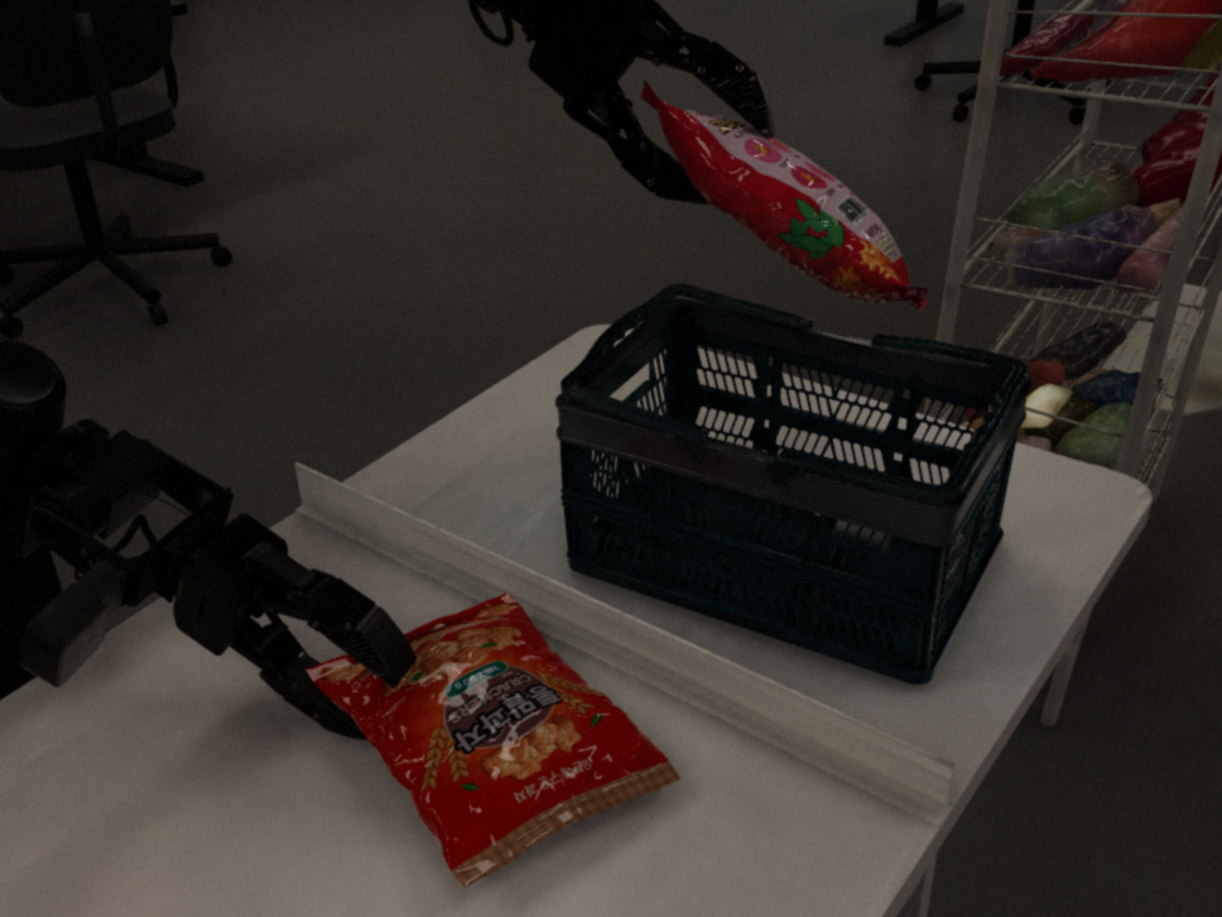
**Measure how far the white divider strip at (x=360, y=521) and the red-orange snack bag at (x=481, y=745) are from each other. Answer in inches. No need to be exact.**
13

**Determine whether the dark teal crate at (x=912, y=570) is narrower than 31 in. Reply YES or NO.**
YES

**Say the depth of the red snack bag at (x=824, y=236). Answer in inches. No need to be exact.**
31

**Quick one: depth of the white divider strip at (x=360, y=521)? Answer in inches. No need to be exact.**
42

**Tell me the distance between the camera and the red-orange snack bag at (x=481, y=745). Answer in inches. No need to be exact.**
31

